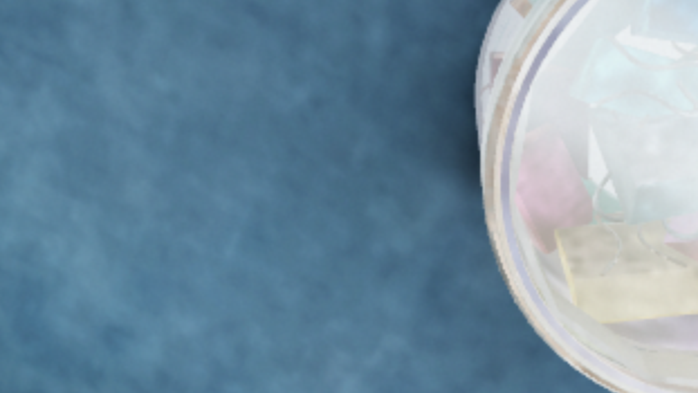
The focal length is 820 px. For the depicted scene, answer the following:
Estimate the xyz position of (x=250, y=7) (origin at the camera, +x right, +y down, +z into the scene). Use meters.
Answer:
(-0.024, -0.047, 0.207)

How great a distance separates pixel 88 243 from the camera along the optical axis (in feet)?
0.770

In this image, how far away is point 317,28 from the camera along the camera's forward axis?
0.207 meters

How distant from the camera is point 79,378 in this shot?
250 millimetres

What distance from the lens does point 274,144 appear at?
21.9cm

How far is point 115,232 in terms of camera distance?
233mm

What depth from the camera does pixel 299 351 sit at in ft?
0.788

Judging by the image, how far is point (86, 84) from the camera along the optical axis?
21.9 centimetres

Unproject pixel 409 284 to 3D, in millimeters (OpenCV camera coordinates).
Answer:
(17, 24, 229)

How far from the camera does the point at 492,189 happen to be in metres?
0.143

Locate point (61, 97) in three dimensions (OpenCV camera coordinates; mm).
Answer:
(-73, -26, 221)

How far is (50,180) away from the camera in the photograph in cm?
22.9
